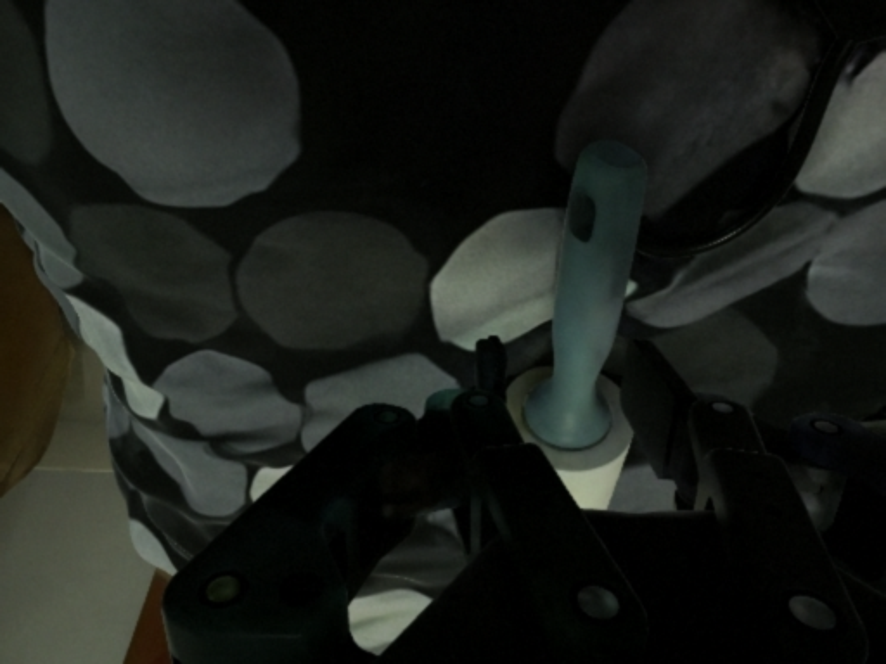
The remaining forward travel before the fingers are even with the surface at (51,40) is 43 millimetres.
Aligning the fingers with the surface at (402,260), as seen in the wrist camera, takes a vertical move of 11 millimetres up.
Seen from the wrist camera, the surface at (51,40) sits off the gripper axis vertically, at 89 millimetres up.
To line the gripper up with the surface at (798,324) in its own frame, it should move 122 millimetres to the right and 21 millimetres down.
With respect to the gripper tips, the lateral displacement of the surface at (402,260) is 52 millimetres to the left.
